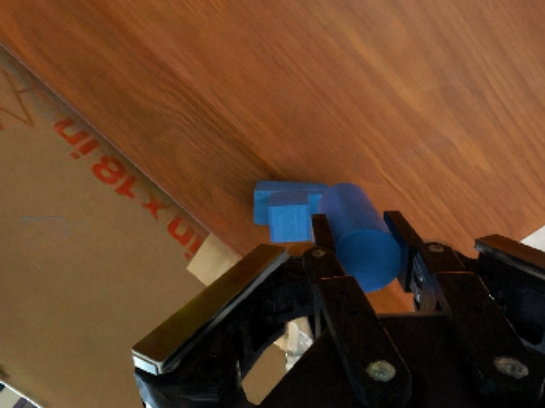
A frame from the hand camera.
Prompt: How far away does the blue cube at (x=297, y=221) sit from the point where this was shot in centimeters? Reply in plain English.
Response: Seen from the camera, the blue cube at (x=297, y=221) lies at a depth of 25.0 centimeters.

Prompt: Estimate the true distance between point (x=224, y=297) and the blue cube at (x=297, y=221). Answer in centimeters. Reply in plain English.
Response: Point (x=224, y=297) and the blue cube at (x=297, y=221) sit about 15.6 centimeters from each other.

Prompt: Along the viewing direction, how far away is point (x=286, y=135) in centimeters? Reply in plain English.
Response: The range from the camera to point (x=286, y=135) is 28.6 centimeters.

